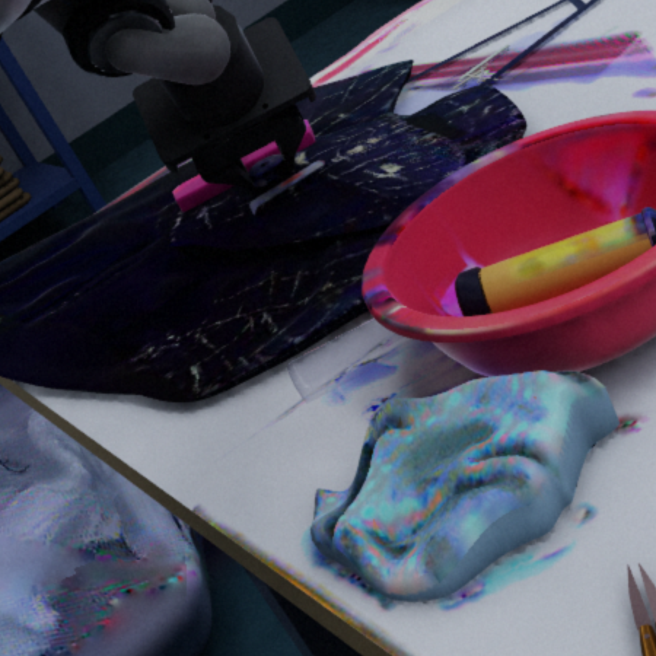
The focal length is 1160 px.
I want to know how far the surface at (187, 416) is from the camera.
That's 25.5 inches.
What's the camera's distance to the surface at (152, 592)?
Around 64.4 inches.
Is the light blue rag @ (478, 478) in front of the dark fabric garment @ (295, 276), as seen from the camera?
Yes.
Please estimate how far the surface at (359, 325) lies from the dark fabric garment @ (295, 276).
Around 3.0 inches.
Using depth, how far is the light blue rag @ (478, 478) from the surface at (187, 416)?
Estimated: 9.6 inches.
